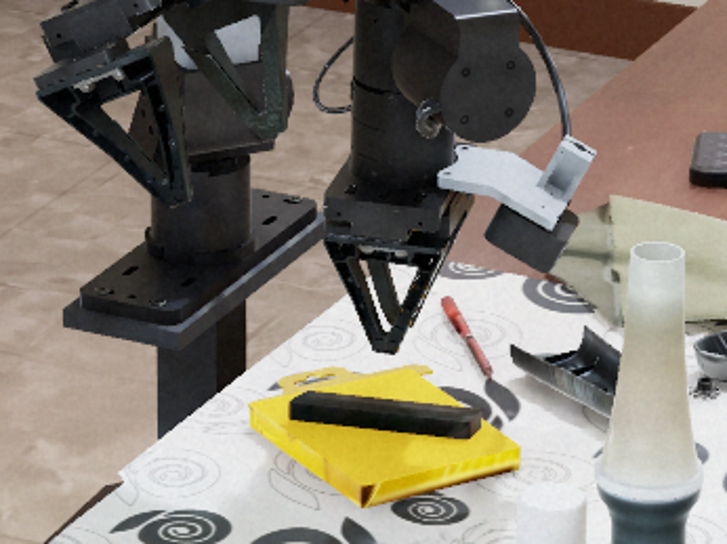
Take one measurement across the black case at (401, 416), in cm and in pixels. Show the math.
True size: about 10.9 cm
Endpoints: (288, 404), (480, 425)
Apparent size = sqrt((480 - 288)^2 + (425 - 404)^2) = 193 px
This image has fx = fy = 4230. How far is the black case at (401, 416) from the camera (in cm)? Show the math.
Depth = focal length * true size / apparent size = 4230 * 10.9 / 193 = 238.9 cm
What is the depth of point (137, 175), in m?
1.94
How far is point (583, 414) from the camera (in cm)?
242.1
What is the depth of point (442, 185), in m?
2.29
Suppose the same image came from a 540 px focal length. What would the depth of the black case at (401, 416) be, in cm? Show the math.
Depth = focal length * true size / apparent size = 540 * 10.9 / 193 = 30.5 cm
